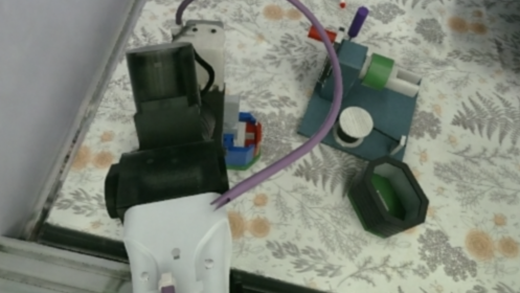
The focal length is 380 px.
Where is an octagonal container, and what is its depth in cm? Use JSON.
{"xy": [371, 189], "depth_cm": 49.7}
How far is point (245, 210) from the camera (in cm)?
55.6
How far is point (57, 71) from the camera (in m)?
0.586
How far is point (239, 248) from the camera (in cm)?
53.2
